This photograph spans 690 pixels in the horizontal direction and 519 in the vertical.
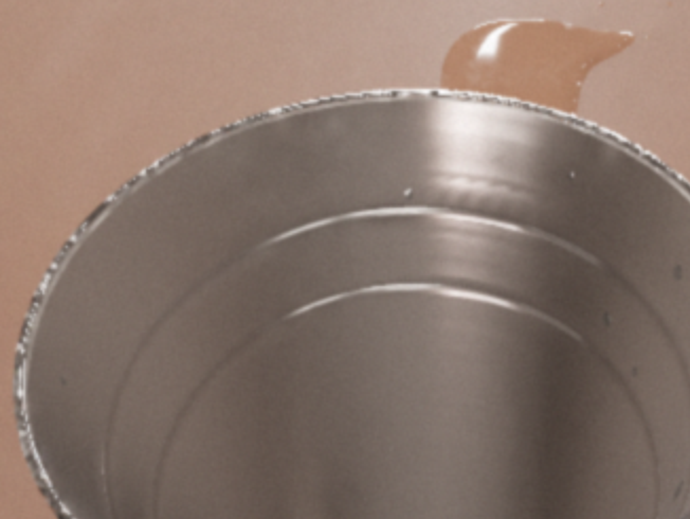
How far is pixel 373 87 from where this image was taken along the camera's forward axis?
407 mm

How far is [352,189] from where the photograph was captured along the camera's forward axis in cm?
9.2

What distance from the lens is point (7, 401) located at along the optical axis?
30.9 centimetres

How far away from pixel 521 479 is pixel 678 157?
29.0 centimetres

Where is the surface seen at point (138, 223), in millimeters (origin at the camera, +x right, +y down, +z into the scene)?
(-15, -3, 83)

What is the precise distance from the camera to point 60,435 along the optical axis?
7.1cm

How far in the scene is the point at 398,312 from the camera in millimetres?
98

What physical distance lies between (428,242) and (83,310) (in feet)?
0.099

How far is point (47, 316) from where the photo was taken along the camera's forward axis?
7.4 cm

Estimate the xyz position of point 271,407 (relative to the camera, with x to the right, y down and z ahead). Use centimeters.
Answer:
(-0.6, 1.3, 9.7)

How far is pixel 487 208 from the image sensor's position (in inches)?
3.58

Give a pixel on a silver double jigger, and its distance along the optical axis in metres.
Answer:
[265,346], 0.095 metres

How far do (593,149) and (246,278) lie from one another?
0.030 m

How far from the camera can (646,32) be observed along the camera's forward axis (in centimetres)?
42.6
